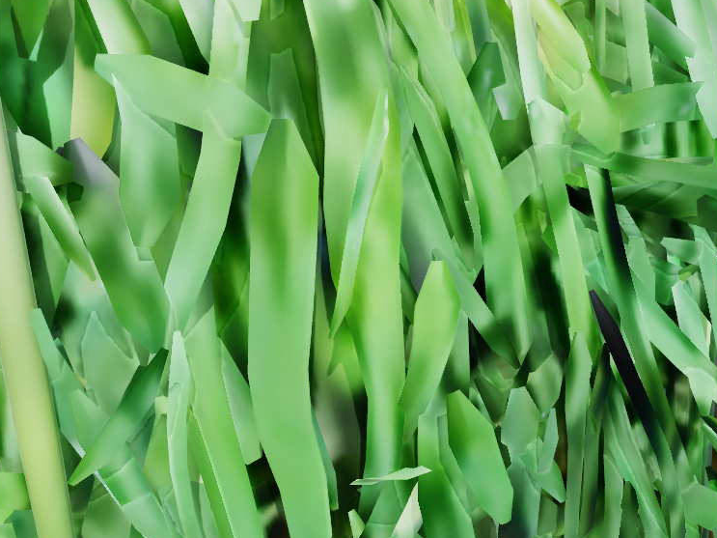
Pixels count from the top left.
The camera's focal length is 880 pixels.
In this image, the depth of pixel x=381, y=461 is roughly 0.167 meters.
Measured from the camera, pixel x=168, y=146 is 0.141 meters away.
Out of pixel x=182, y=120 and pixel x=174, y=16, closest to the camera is pixel x=182, y=120.
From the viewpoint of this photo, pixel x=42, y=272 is 0.149 meters away.
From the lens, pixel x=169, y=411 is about 0.153 meters away.
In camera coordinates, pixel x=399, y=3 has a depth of 0.149 meters.
